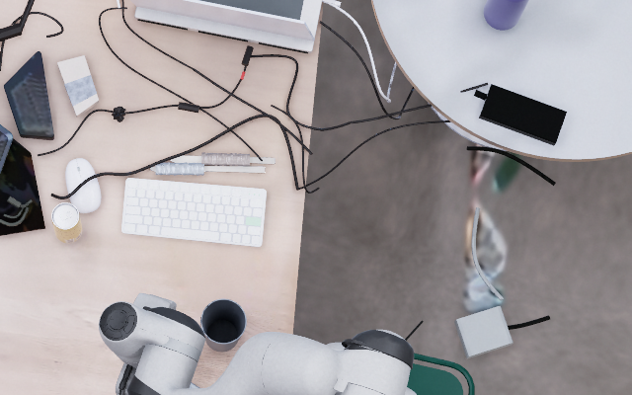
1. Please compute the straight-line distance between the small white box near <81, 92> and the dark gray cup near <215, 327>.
Close to 1.8 ft.
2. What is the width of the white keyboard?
It's about 0.4 ft across.
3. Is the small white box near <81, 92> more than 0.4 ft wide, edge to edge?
Nope.
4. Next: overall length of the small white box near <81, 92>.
My estimate is 0.4 ft.
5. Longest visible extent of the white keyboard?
Probably 0.9 ft.
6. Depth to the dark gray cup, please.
The camera is 14.5 ft from the dark gray cup.
